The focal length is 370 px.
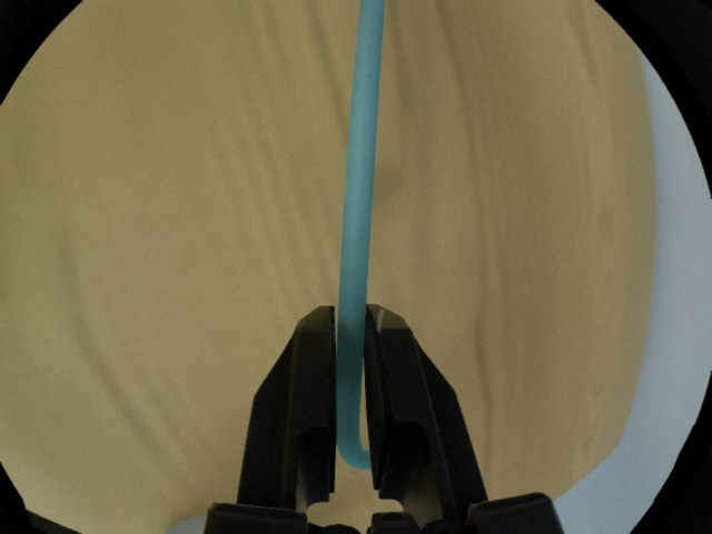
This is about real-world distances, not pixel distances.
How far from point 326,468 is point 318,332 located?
2.9cm

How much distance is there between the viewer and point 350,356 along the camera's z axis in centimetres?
9.4

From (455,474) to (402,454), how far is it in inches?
0.43

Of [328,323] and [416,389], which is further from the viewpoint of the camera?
[328,323]

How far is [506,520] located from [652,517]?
0.023m

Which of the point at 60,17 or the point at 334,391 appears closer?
the point at 60,17

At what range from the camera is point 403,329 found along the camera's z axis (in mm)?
77

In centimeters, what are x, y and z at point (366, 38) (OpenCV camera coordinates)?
(0.3, -6.3, 8.7)

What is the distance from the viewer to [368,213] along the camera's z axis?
0.302 feet

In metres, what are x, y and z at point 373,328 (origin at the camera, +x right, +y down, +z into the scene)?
(0.004, 0.014, 0.082)

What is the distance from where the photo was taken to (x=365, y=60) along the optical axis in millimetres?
88

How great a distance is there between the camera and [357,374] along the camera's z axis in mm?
96

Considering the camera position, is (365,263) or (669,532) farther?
(365,263)

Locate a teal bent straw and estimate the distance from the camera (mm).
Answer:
(355,241), 91 mm

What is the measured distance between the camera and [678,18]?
0.37 inches

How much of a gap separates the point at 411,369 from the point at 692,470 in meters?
0.058

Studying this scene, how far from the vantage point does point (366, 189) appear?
3.58 inches

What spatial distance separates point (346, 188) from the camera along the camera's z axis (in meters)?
0.092
